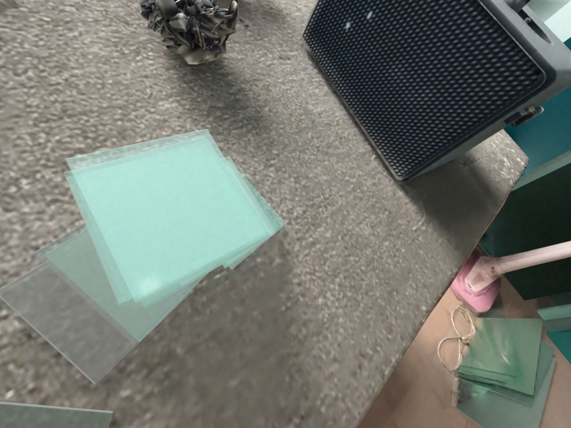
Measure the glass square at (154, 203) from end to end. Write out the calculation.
Real size: about 6.7 cm
Edges: (100, 231), (229, 166)
Size in pixels = sqrt((229 - 100)^2 + (231 - 166)^2) = 144 px
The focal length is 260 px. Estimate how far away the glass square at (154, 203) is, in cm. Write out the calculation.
Distance from the camera = focal length * real size / size in pixels = 260 * 6.7 / 144 = 12.1 cm
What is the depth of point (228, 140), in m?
0.231
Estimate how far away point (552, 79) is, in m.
0.185
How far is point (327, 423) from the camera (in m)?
0.168
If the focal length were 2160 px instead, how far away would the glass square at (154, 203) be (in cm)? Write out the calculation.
Distance from the camera = focal length * real size / size in pixels = 2160 * 6.7 / 144 = 100.5 cm
